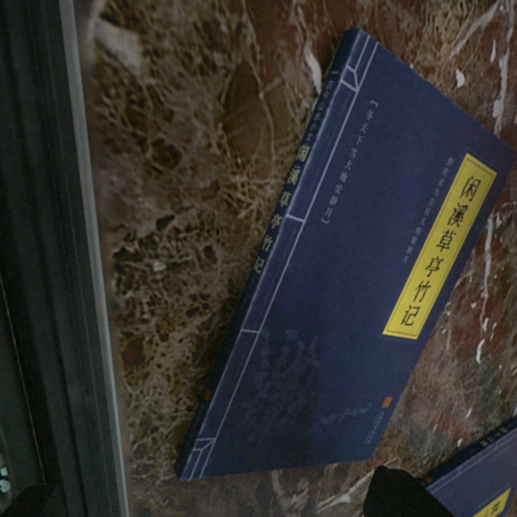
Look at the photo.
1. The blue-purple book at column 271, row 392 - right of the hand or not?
yes
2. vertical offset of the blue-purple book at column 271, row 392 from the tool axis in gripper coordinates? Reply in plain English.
Go 4.5cm down.
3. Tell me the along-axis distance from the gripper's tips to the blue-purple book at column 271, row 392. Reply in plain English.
About 8.2cm along the axis.
